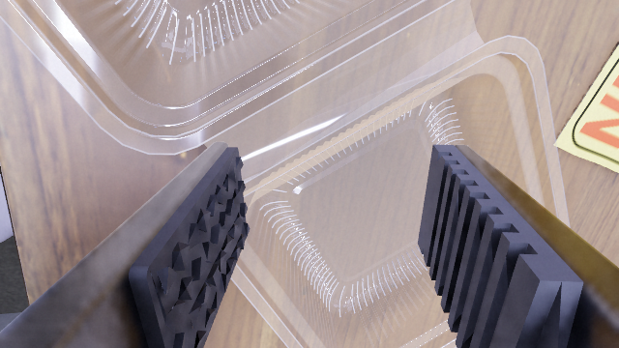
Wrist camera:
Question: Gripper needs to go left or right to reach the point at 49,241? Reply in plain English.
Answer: Horizontally, the point at 49,241 is offset from the gripper to the left.

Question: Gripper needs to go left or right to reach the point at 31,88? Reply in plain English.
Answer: Horizontally, the point at 31,88 is offset from the gripper to the left.

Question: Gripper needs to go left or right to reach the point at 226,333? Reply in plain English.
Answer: Horizontally, the point at 226,333 is offset from the gripper to the left.

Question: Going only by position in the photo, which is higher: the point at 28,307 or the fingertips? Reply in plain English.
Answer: The fingertips are higher in the photo.

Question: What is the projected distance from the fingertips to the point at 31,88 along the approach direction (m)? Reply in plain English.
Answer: Along where the gripper points, the separation between its tips and the point at 31,88 is 0.050 meters.

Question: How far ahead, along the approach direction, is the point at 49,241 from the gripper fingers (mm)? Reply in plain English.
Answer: Depth-wise, along the approach, the point at 49,241 lies in front of the fingers by 45 millimeters.

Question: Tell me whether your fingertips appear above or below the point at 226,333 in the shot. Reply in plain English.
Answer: The fingertips appear above the point at 226,333 in the shot.

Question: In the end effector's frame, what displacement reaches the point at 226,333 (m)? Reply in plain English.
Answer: The fingertips will meet the point at 226,333 after a gripper-frame move of 0.057 meters left, 0.126 meters down and 0.065 meters forward.

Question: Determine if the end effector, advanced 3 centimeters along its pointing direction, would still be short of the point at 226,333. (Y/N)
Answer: Y.

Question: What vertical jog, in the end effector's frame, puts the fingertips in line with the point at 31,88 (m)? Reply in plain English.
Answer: The TCP, moving up or down in gripper coordinates to center on the point at 31,88, needs to go 0.012 meters up.

